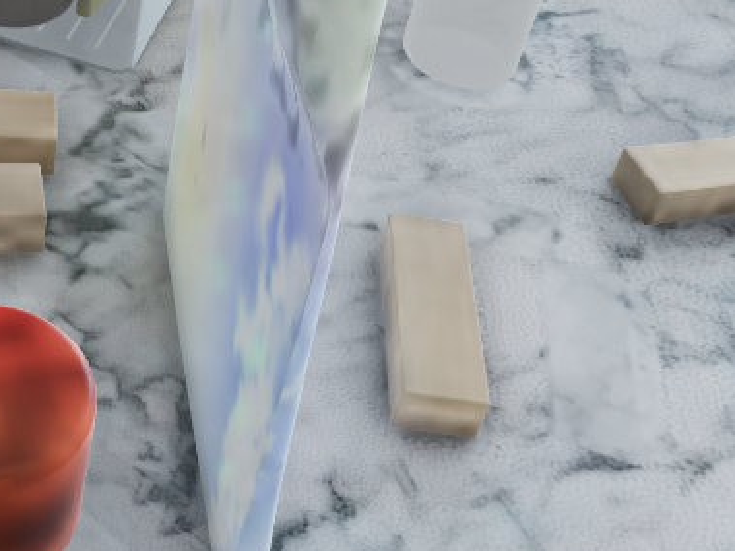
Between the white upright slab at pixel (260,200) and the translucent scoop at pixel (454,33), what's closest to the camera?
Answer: the white upright slab
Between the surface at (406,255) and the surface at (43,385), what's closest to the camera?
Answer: the surface at (43,385)
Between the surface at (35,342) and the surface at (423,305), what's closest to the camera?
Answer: the surface at (35,342)
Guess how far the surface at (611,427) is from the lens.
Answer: approx. 403 mm
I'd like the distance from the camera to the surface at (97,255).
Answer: approx. 405 mm
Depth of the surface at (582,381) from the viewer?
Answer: approx. 414 mm
